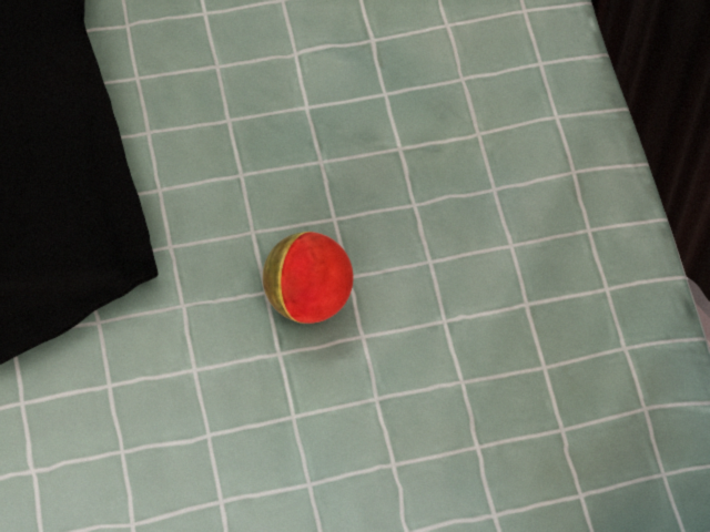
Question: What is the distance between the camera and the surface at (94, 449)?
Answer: about 1.16 m

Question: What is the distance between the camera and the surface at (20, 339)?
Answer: about 1.18 m

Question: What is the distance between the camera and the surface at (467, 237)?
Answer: about 1.23 m

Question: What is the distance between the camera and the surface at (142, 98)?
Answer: about 1.27 m

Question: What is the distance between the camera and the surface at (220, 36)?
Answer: about 1.29 m

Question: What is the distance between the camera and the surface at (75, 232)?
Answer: about 1.21 m

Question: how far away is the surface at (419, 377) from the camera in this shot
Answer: about 1.19 m

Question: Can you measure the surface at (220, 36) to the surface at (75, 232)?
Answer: about 0.16 m

